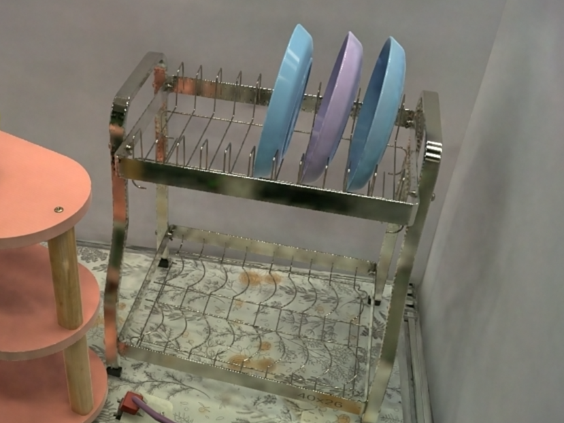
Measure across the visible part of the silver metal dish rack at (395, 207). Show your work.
True span ≈ 40.1 cm
Edge pixels: (113, 219), (414, 262)
Apparent span = √((414 - 113)² + (262 - 219)²) = 304 px
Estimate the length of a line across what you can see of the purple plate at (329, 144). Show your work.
True span ≈ 17.7 cm
Edge pixels: (310, 183), (358, 40)
Apparent span = √((358 - 310)² + (183 - 40)²) = 151 px
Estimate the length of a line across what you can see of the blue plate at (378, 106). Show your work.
True span ≈ 17.9 cm
Edge pixels: (355, 190), (399, 44)
Apparent span = √((399 - 355)² + (190 - 44)²) = 152 px
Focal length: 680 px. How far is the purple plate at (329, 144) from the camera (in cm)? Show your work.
Depth = focal length · true span / apparent span = 680 · 17.7 / 151 = 79.7 cm
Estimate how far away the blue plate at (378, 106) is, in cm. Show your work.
Depth = focal length · true span / apparent span = 680 · 17.9 / 152 = 80.1 cm
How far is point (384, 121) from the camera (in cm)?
76.8
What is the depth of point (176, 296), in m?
1.171
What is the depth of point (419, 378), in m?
1.073
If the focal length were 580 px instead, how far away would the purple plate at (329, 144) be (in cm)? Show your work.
Depth = focal length · true span / apparent span = 580 · 17.7 / 151 = 68.0 cm
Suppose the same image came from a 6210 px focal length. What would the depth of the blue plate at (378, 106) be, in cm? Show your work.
Depth = focal length · true span / apparent span = 6210 · 17.9 / 152 = 731.3 cm
